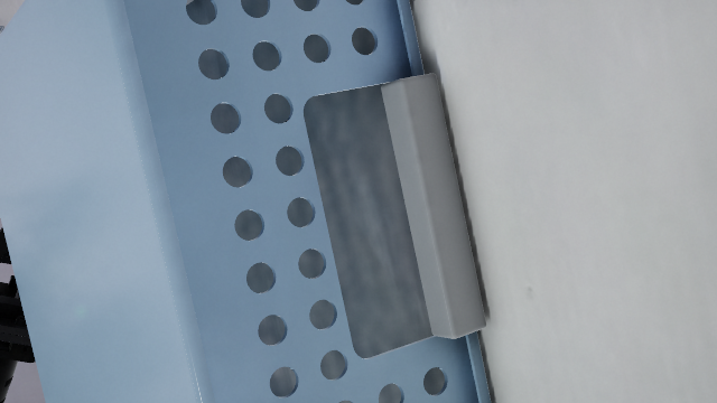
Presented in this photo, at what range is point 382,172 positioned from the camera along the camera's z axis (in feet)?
0.943

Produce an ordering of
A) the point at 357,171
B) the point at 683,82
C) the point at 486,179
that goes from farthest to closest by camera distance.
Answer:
the point at 357,171, the point at 486,179, the point at 683,82

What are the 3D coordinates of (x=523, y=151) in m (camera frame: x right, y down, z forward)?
(0.044, -0.013, 0.226)

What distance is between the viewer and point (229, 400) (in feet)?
0.748

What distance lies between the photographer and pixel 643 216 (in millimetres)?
197

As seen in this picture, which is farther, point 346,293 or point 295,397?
point 346,293

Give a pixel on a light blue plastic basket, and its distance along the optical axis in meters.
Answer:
(78, 170), 0.281 meters

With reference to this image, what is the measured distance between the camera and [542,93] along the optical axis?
0.708 feet

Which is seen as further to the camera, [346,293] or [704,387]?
[346,293]

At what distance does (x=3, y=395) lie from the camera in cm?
60.5

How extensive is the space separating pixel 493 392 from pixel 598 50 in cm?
11.4

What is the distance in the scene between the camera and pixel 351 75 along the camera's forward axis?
24.7 centimetres

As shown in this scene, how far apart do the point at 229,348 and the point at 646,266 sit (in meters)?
0.108

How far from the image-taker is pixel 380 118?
0.922ft

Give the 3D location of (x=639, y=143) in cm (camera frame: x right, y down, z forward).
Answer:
(6.3, -1.3, 19.4)

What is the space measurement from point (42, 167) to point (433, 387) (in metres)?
0.170

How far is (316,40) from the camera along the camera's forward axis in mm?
305

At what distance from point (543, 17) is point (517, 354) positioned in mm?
97
